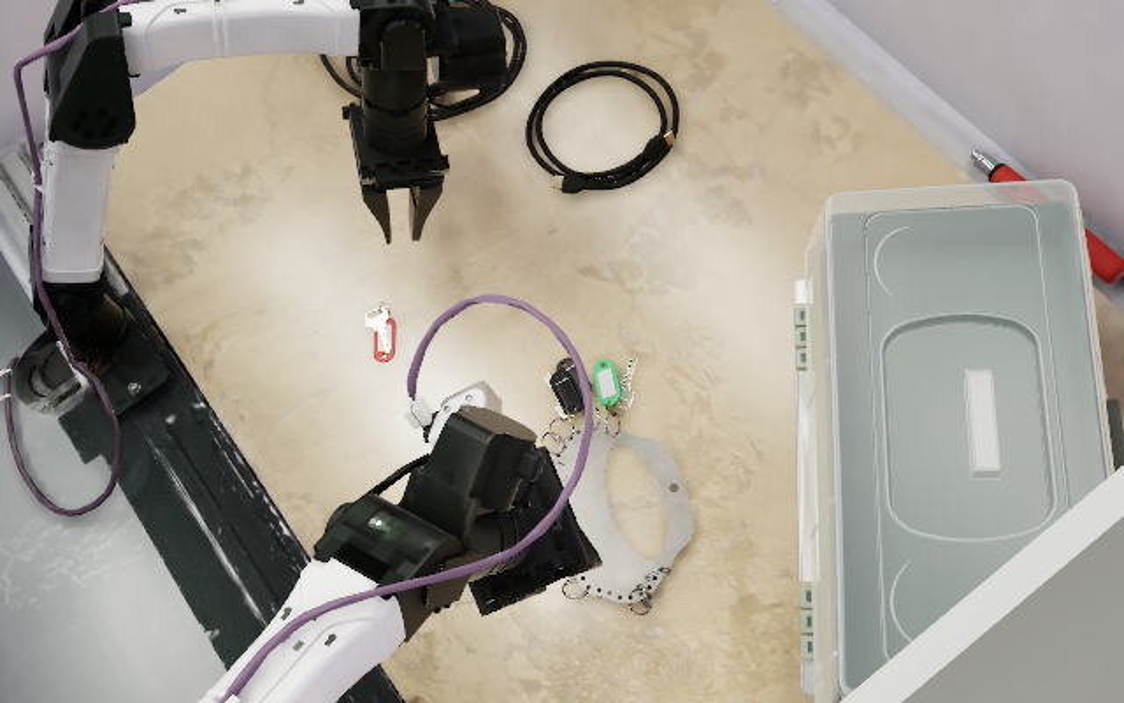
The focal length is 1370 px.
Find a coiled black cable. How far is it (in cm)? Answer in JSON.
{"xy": [578, 181], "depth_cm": 135.3}
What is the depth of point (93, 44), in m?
1.009
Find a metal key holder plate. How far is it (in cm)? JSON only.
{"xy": [612, 550], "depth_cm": 118.8}
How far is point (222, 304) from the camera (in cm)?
139.5
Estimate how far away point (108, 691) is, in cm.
122.6
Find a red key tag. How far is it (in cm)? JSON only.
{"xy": [378, 322], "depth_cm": 134.1}
